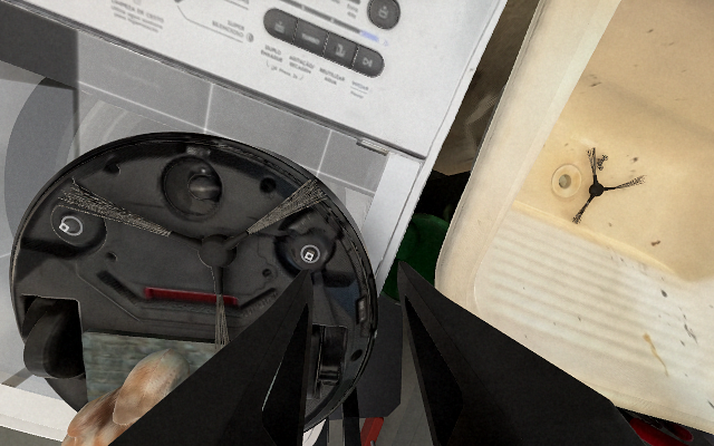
I want to know how far the washing machine button @ 369,64 is from the camera. Measure in centimeters. A rough figure will do. Reply in plain English.
Relative to the camera, the washing machine button @ 369,64 sits at a depth of 21 cm.
How much further away from here is the point at 687,95 than the black side brush @ 220,250? Measure in centimeters. A rough figure will do. Reply in plain English.
Behind the black side brush @ 220,250, at a greater camera distance, sits the point at 687,95, by 17 cm.
What's the range from the camera to the point at 668,20? Measure in centimeters. A rough figure will do. Reply in plain English.
From the viewpoint of this photo, the point at 668,20 is 27 cm away.
